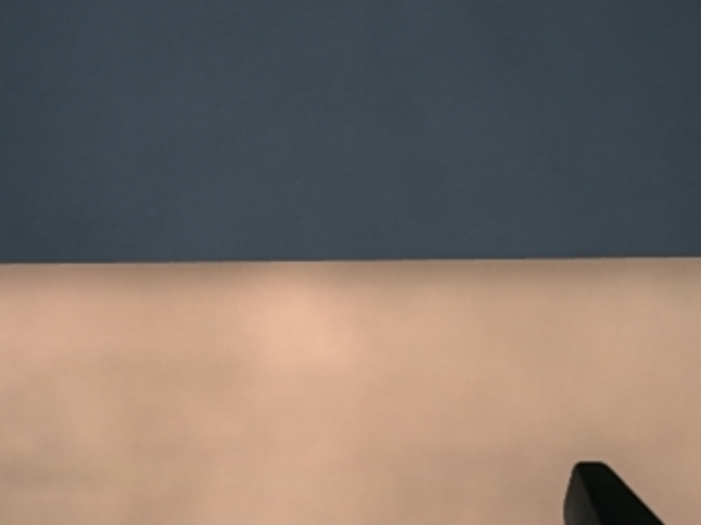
Q: Taking depth into account, what's the distance between the spot at (666, 90) and the spot at (196, 452)?
(1) 99 millimeters
(2) 205 millimeters
(3) 48 millimeters
A: 1
Q: How far back from the lens is the spot at (376, 26)?
(1) 435 millimeters
(2) 136 millimeters
(3) 200 millimeters
(4) 295 millimeters
A: 2
Q: depth from camera for the spot at (592, 324)
(1) 60 millimeters
(2) 97 millimeters
(3) 158 millimeters
A: 3
Q: Camera-to-spot at (666, 90) range?
(1) 68 millimeters
(2) 140 millimeters
(3) 288 millimeters
A: 2
Q: the depth at the spot at (562, 428)?
(1) 239 millimeters
(2) 350 millimeters
(3) 511 millimeters
(4) 164 millimeters
A: 4
Q: please estimate depth for the spot at (602, 200)
(1) 145 millimeters
(2) 375 millimeters
(3) 233 millimeters
A: 1
Q: Distance from the spot at (592, 324) to the spot at (266, 476)?
(1) 64 millimeters
(2) 44 millimeters
A: 1
